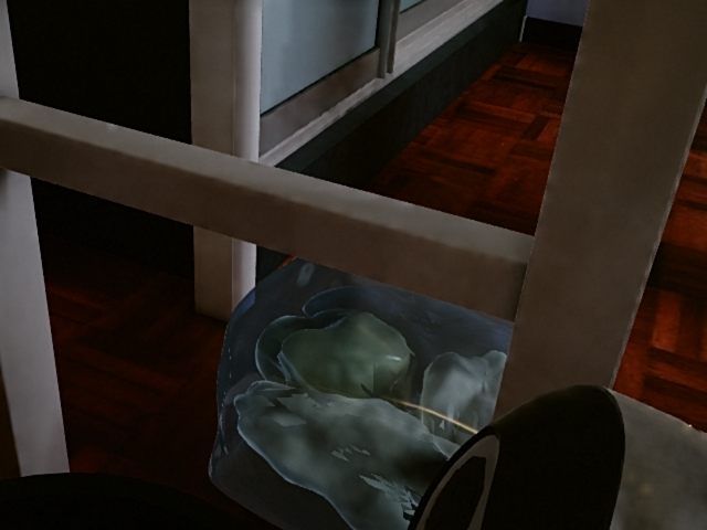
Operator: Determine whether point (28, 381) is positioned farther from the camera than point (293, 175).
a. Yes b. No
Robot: a
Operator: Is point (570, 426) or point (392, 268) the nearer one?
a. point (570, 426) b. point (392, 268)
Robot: a
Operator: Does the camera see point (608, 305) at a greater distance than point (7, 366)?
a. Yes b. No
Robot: b
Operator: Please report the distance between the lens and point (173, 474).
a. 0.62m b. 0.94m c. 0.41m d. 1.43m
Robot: a
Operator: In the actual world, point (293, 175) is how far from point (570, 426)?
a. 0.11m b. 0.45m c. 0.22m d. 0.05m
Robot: c
